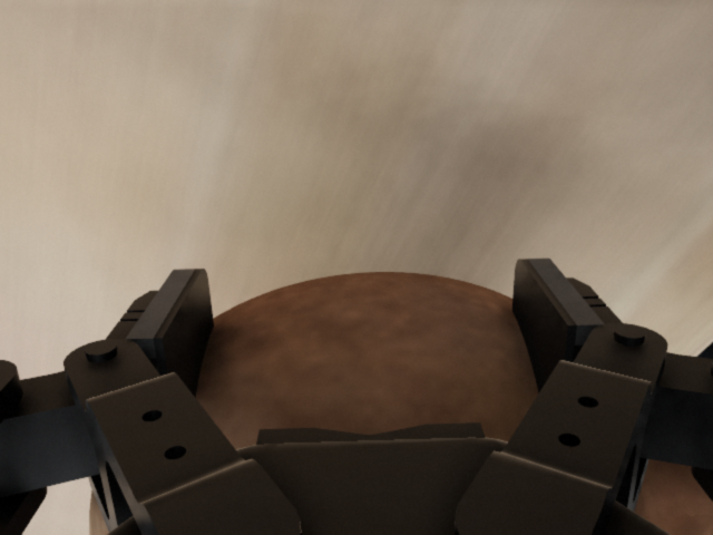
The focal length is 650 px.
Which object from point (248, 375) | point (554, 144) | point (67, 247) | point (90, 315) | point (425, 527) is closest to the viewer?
point (425, 527)

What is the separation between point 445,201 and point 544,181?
3.7 cm

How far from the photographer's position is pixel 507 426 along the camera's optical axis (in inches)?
5.02

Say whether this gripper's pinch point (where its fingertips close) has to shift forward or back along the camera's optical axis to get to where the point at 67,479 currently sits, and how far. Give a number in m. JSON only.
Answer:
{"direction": "back", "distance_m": 0.048}

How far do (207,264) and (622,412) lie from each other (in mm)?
206

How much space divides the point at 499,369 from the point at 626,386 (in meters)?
0.050

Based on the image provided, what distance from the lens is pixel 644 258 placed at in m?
0.269

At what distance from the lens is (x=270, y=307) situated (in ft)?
0.501

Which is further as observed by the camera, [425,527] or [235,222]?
[235,222]

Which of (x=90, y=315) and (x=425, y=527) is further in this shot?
(x=90, y=315)

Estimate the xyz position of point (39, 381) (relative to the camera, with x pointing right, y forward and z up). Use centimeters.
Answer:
(-5.4, 11.0, -1.9)

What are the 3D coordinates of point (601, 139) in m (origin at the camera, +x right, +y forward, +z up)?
(0.087, 0.229, 0.045)

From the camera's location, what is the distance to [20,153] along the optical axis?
8.82 inches

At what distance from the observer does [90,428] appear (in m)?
0.091

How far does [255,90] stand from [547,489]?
0.176m

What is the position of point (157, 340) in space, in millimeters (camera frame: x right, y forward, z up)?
(-35, 115, -13)

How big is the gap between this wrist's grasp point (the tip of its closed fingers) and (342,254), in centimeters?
10.8

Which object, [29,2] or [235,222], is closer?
[29,2]

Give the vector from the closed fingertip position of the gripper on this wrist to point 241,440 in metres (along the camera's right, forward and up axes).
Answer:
(-0.024, -0.028, -0.026)

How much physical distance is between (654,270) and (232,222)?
6.97 inches

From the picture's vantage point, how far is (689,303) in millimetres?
289

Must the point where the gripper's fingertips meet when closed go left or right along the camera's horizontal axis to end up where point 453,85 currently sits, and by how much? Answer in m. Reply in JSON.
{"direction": "right", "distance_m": 0.031}

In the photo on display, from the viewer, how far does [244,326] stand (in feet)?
0.486

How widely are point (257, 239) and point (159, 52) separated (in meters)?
0.080

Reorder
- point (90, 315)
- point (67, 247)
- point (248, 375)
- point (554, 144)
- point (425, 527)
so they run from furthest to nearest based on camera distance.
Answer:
point (90, 315) > point (67, 247) > point (554, 144) > point (248, 375) > point (425, 527)

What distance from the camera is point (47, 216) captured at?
0.797 ft

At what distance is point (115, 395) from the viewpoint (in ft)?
0.285
